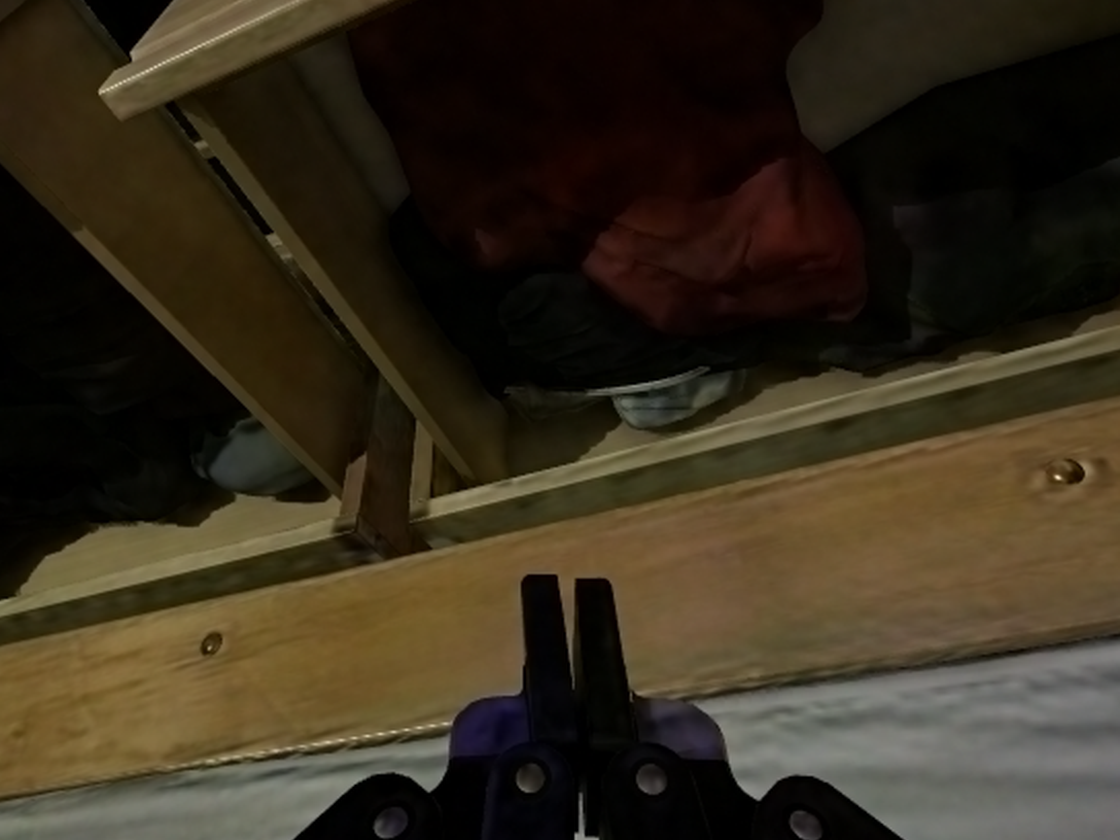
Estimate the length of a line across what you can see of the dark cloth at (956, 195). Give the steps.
Real span: about 18.5 cm
Edge pixels: (926, 90), (996, 330)
Span in pixels = sqrt((996 - 926)^2 + (330 - 90)^2) = 250 px
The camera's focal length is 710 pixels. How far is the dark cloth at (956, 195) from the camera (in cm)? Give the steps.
Depth = focal length * real span / span in pixels = 710 * 18.5 / 250 = 52.5 cm
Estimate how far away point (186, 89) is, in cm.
33.7
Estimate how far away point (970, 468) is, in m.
0.370
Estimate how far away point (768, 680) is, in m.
0.346
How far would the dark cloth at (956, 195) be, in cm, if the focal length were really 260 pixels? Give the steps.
Depth = focal length * real span / span in pixels = 260 * 18.5 / 250 = 19.2 cm
